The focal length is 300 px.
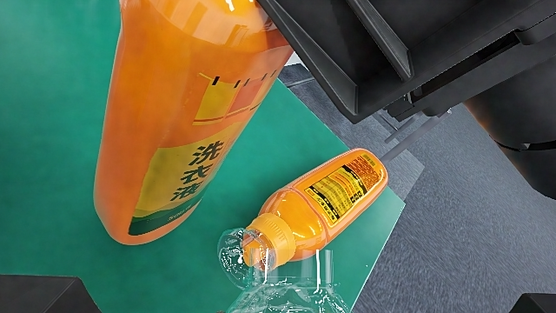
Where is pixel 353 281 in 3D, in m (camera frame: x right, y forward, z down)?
(0.097, 0.390, 0.160)

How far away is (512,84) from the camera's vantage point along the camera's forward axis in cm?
11.1

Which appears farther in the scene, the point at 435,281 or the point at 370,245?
the point at 435,281

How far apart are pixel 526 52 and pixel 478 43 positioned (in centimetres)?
2.5

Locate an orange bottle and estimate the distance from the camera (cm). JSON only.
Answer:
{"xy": [296, 214], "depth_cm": 31.8}

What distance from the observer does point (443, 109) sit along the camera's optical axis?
113 mm

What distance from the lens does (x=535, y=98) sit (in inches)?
4.44

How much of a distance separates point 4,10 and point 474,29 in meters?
0.525

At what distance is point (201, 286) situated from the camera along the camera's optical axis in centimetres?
29.2

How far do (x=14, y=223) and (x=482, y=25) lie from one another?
0.332 meters

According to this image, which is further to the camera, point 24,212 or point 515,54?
point 24,212

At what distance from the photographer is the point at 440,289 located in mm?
1640

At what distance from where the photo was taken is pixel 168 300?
0.270 meters

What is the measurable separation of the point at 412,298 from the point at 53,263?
5.320 ft

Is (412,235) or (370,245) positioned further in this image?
(412,235)

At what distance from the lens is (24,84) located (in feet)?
1.097

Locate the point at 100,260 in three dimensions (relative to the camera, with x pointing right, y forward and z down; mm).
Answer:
(-154, 263, 90)

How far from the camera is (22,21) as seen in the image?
390 mm
